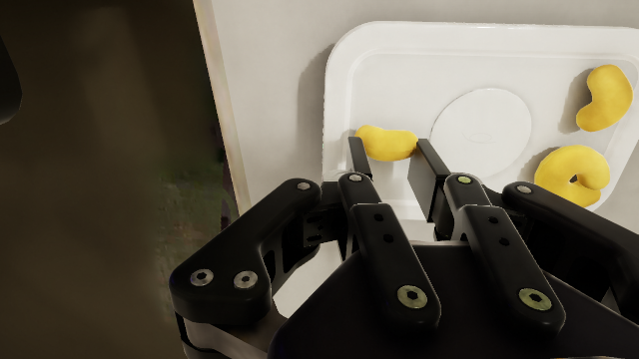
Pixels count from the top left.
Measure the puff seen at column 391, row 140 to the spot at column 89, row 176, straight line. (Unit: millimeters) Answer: Roughly 1212 mm
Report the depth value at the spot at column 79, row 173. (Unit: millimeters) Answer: Roughly 1110 mm
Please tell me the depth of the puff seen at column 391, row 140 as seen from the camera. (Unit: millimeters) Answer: Roughly 156 mm
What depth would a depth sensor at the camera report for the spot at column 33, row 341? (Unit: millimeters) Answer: Roughly 1524 mm
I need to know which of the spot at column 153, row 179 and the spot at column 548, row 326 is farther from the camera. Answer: The spot at column 153, row 179
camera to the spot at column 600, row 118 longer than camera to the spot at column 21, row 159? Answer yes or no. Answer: No
